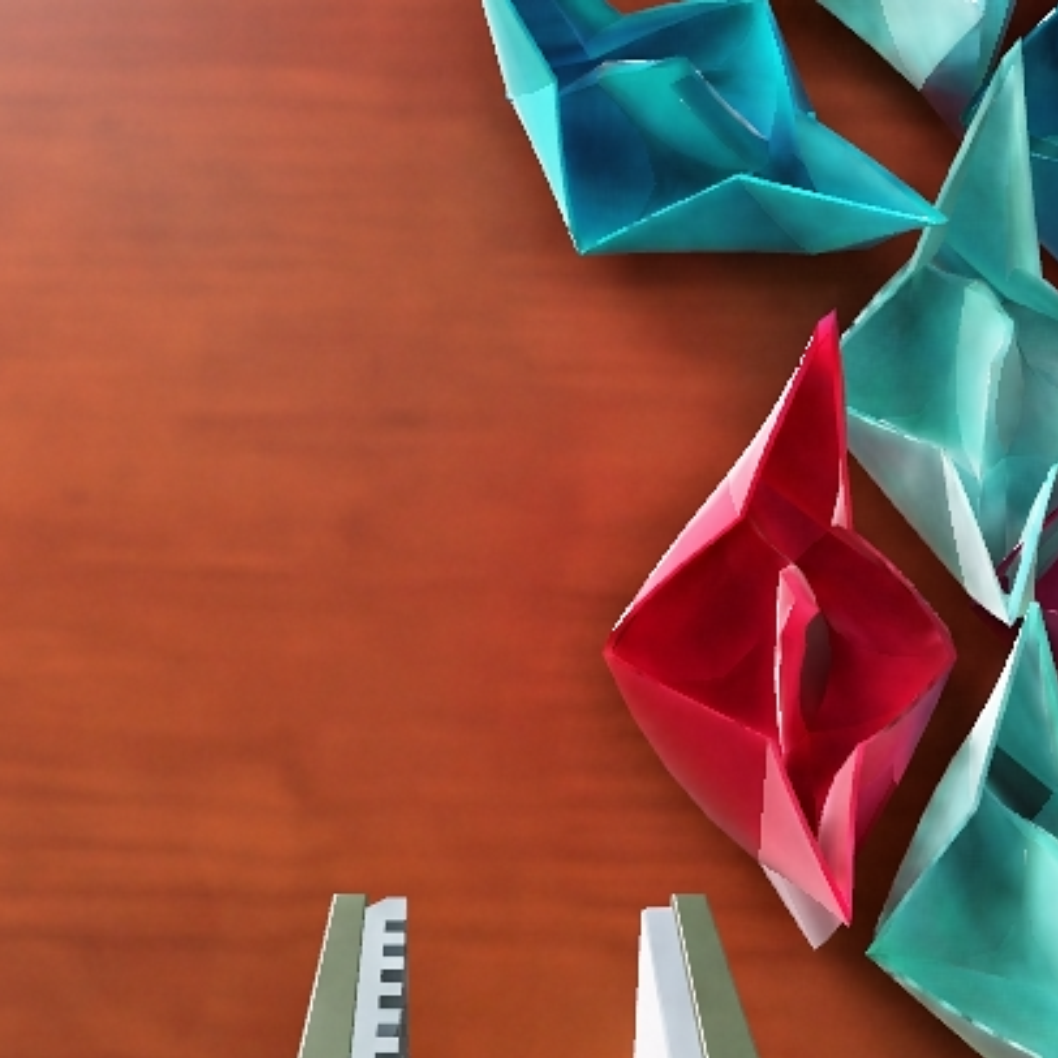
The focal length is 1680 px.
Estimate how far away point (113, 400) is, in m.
0.238
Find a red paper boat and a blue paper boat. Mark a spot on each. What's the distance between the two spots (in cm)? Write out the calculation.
Red paper boat: at (772, 611), depth: about 21.6 cm
Blue paper boat: at (689, 160), depth: about 23.1 cm
Difference across the image: about 6.3 cm
Depth difference = 23.1 - 21.6 = 1.5 cm
Distance = sqrt(difference across the image^2 + depth difference^2) = sqrt(6.3^2 + 1.5^2) = 6.5 cm
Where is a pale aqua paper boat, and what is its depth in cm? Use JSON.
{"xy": [957, 324], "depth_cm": 22.4}
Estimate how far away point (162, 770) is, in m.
0.229
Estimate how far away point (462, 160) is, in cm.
24.5
